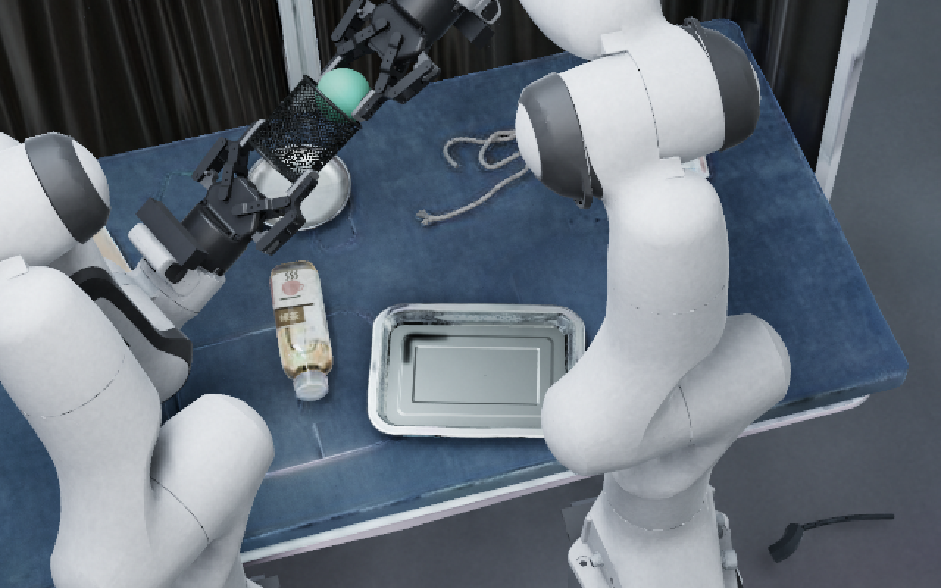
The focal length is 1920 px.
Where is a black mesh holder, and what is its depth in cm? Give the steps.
Pixel: (341, 141)
Endpoints: (272, 167), (332, 103)
Size in pixels = sqrt((332 - 272)^2 + (167 - 103)^2) = 88 px
Physical size ≈ 9.7 cm
Distance = focal length * physical size / size in pixels = 1920 * 9.7 / 88 = 211.6 cm
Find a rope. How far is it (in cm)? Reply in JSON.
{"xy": [497, 138], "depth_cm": 249.3}
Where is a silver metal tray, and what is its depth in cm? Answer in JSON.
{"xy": [447, 391], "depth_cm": 229.4}
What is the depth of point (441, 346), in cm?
232.8
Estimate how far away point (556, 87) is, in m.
1.664
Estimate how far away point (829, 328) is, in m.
2.331
